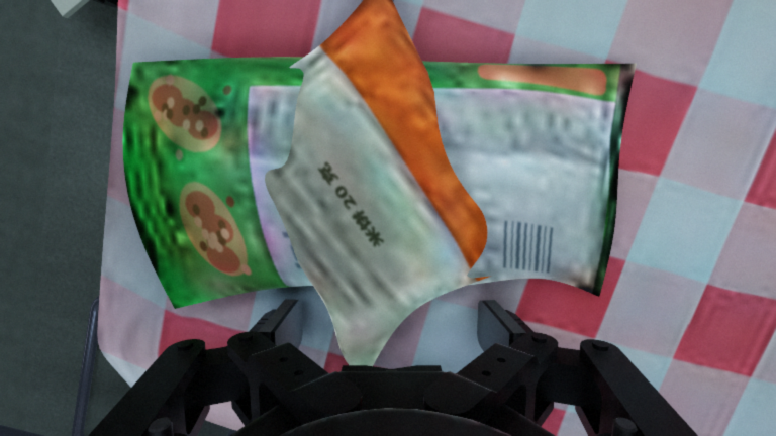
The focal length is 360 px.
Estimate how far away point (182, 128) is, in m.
0.139
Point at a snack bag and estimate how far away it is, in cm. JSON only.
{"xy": [186, 159], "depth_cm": 13.9}
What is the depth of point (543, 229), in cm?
15.1
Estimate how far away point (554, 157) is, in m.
0.146
